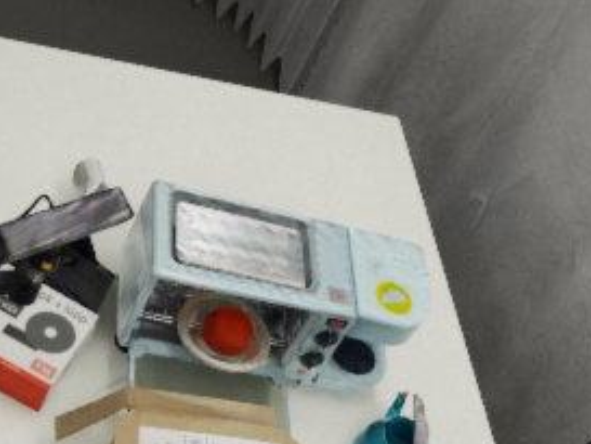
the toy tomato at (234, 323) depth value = 1.87 metres
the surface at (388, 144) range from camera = 2.51 metres
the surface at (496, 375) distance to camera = 2.54 metres
